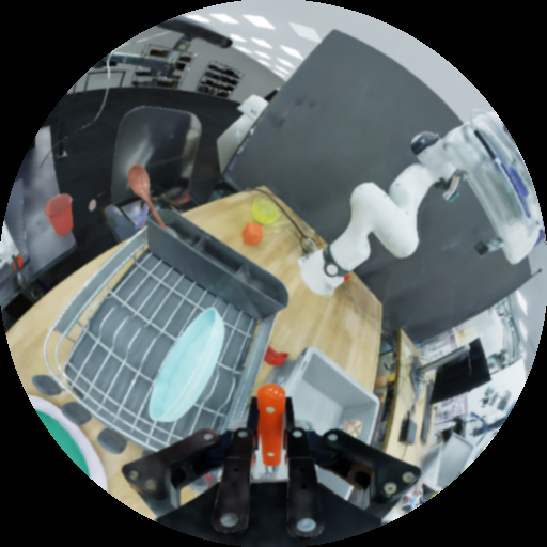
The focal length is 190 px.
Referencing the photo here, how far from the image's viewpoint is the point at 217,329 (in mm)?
197

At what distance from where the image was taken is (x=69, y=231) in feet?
0.895

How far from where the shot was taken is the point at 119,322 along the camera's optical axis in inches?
10.34

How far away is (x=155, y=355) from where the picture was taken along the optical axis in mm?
275

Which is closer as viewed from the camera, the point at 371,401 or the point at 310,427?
the point at 310,427

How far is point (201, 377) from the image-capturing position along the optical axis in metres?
0.154

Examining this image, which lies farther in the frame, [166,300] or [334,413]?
[334,413]

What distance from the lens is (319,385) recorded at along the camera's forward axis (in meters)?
0.421

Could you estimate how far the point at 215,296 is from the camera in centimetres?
39.9

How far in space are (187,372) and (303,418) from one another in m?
0.337

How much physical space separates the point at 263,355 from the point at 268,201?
0.603 metres

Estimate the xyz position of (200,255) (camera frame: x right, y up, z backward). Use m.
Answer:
(-0.123, 0.030, -0.302)

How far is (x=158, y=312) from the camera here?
0.317 metres

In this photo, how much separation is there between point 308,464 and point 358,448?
0.028 meters

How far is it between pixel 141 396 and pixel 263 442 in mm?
269

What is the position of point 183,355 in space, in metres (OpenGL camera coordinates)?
(-0.159, -0.144, -0.287)

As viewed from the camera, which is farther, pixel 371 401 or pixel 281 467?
pixel 371 401

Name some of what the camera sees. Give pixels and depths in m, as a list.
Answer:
- light blue plate (184, 392): 0.138 m
- brown wooden spoon (142, 181): 0.251 m
- orange block (253, 236): 0.577 m
- red cup (66, 225): 0.251 m
- cutlery caddy (234, 282): 0.327 m
- yellow green bowl (264, 208): 0.744 m
